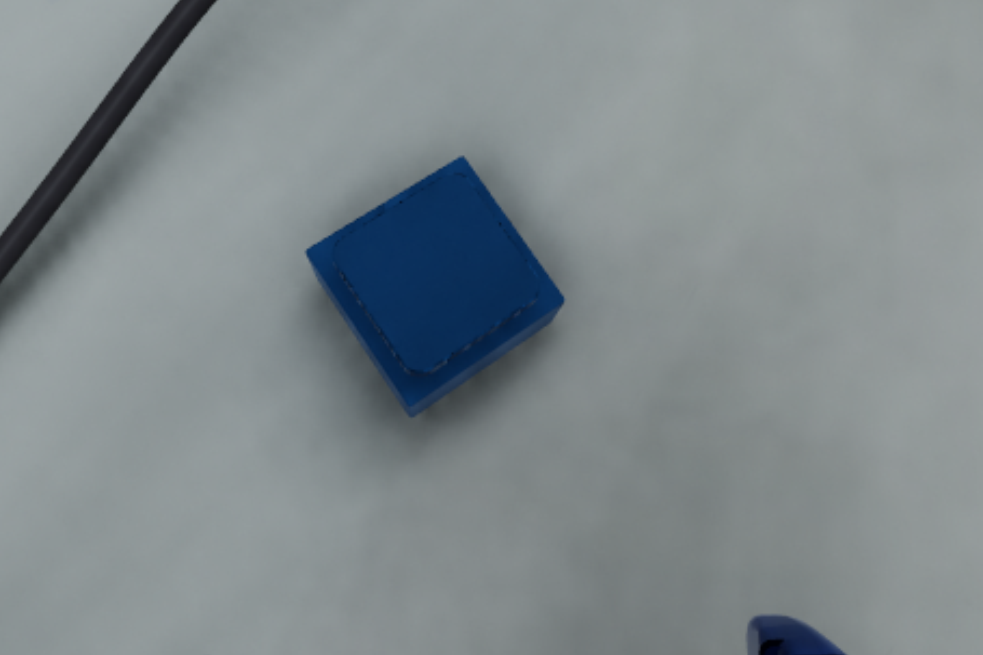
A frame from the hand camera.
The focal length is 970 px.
Q: Is the blue block near <426, 279>'s width under 8 cm? Answer yes or no.
A: Yes
